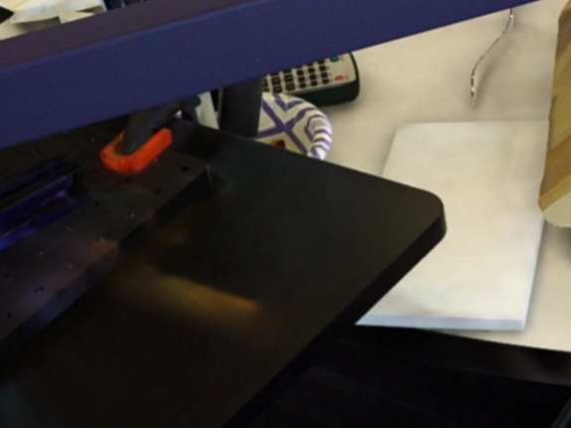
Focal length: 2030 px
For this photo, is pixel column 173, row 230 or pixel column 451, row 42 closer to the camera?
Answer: Pixel column 173, row 230.
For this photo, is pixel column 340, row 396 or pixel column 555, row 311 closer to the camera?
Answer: Pixel column 555, row 311.
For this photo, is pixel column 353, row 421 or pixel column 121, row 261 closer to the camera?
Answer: Pixel column 121, row 261.
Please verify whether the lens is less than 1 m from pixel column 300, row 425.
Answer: No.
